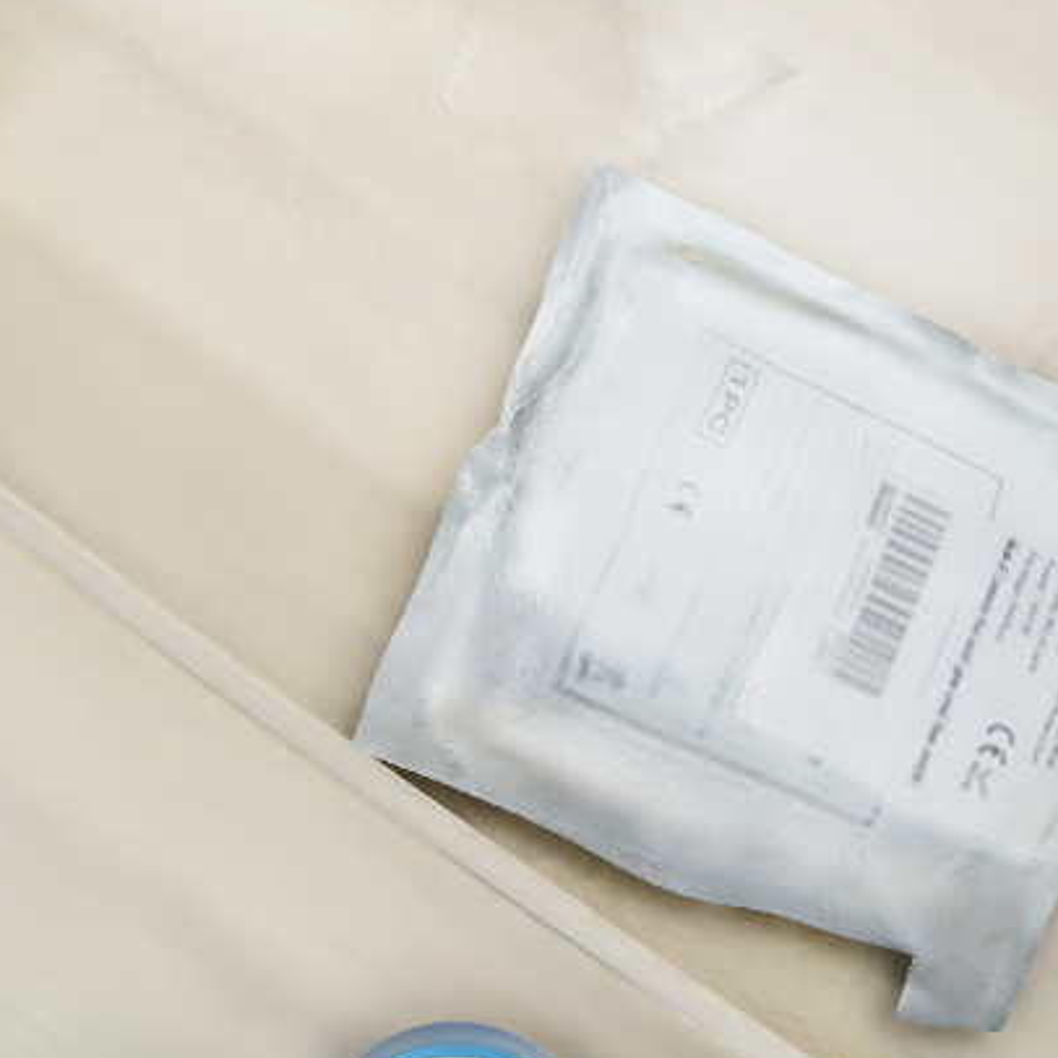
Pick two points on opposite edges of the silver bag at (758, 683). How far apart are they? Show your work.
Actual span: about 15.0 cm
Opposite edges: (658, 885), (937, 326)
Apparent span = sqrt((937 - 658)^2 + (885 - 326)^2) = 625 px
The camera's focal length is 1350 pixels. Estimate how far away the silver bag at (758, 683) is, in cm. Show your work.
Depth = focal length * actual span / apparent span = 1350 * 15.0 / 625 = 32.4 cm
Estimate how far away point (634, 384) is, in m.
0.300
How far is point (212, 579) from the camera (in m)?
0.313
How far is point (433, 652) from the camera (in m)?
0.301
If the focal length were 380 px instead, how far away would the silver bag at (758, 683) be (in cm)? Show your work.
Depth = focal length * actual span / apparent span = 380 * 15.0 / 625 = 9.1 cm
